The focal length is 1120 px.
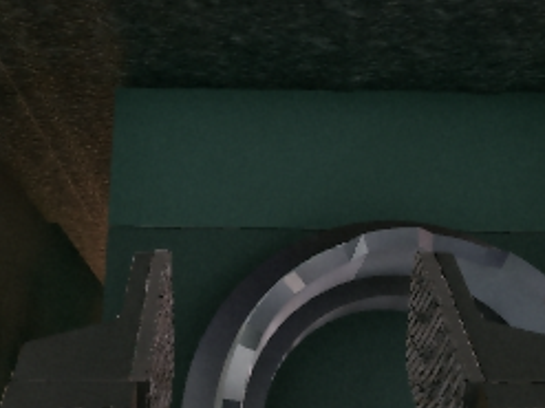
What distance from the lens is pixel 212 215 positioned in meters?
0.344

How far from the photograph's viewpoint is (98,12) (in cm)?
30.0

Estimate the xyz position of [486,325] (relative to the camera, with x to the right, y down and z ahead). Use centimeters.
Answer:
(2.7, 1.5, 14.1)

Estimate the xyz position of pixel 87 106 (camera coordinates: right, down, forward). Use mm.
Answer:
(-63, -33, 379)

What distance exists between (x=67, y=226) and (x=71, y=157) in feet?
0.410

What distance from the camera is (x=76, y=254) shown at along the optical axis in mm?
650

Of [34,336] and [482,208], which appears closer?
[482,208]

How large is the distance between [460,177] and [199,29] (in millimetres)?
96

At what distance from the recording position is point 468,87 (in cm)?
35.1

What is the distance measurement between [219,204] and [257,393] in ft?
0.217

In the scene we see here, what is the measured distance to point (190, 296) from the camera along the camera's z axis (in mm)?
338

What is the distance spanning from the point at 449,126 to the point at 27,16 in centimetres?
13.4

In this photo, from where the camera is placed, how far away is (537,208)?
0.348 meters

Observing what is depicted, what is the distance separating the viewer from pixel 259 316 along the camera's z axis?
27.3cm

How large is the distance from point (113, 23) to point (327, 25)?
58mm

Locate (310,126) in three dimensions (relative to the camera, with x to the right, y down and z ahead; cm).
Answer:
(1.2, -2.4, 35.2)

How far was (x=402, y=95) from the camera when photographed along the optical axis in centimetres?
35.5

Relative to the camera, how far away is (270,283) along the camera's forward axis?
31.5 cm

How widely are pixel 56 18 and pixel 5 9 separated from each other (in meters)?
0.015
